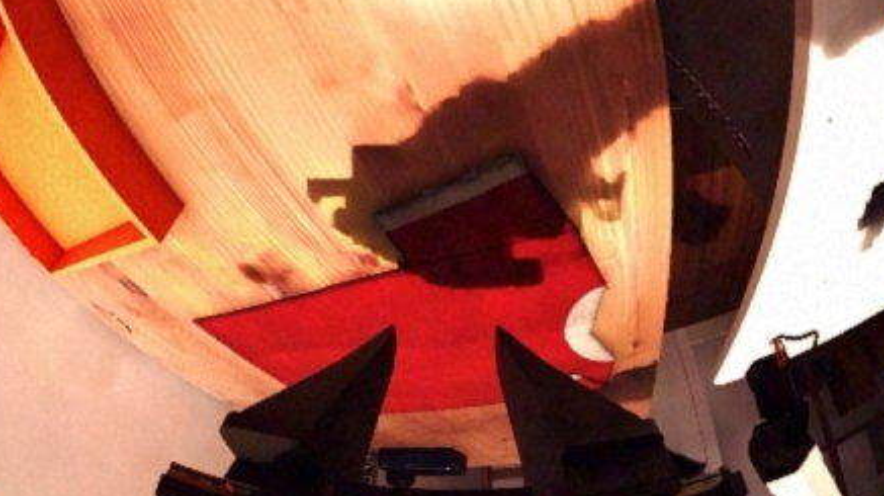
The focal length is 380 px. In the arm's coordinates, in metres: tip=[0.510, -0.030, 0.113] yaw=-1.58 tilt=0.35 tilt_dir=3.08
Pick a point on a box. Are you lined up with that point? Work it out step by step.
Box: at (31, 169)
Where the gripper would land: (451, 197)
Offset right in the picture: about -0.396 m
Offset up in the picture: about 0.038 m
Picture right, in the arm's axes = (cos(yaw), sin(yaw)) = (cos(-1.58), sin(-1.58)) = (-0.009, -1.000)
Picture up, in the arm's axes = (-sin(yaw), cos(yaw)) = (1.000, -0.009)
Move = offset right * picture right + offset up * picture up = -0.396 * (-0.009, -1.000) + 0.038 * (1.000, -0.009) = (0.042, 0.396) m
Target = tip + move = (0.510, -0.030) + (0.042, 0.396) = (0.552, 0.366) m
Distance to move = sqrt(0.042^2 + 0.396^2) = 0.398 m
Lined up (within 0.02 m)? 0.398 >= 0.02, so no
